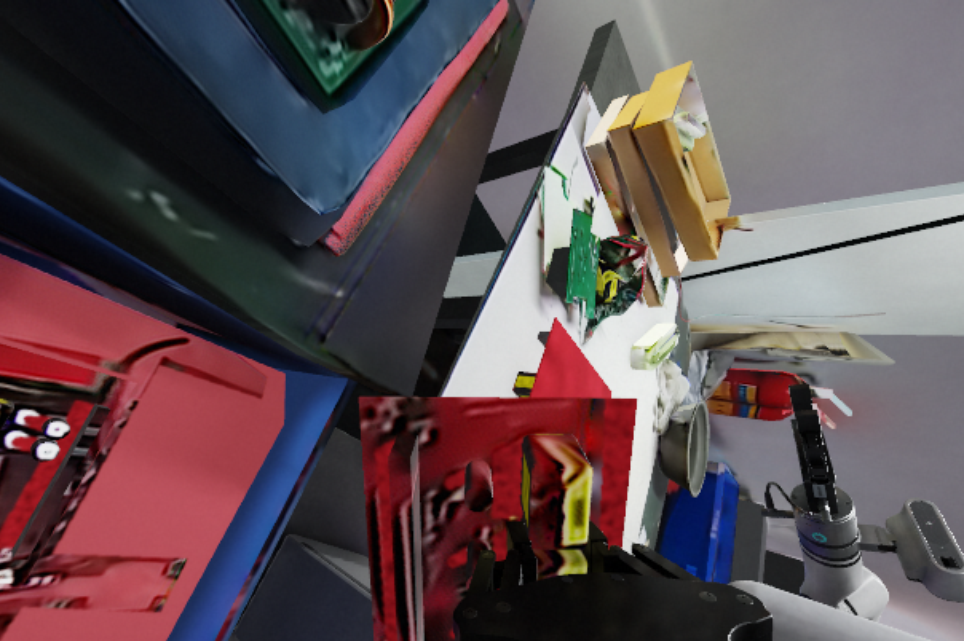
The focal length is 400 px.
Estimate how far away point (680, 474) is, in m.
0.77
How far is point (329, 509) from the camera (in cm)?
77.3
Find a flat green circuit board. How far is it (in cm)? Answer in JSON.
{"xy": [575, 265], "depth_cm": 43.4}
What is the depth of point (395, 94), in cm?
34.0
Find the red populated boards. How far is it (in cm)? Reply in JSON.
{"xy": [115, 590], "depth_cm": 38.5}
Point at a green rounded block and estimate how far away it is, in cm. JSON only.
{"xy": [643, 354], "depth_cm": 64.9}
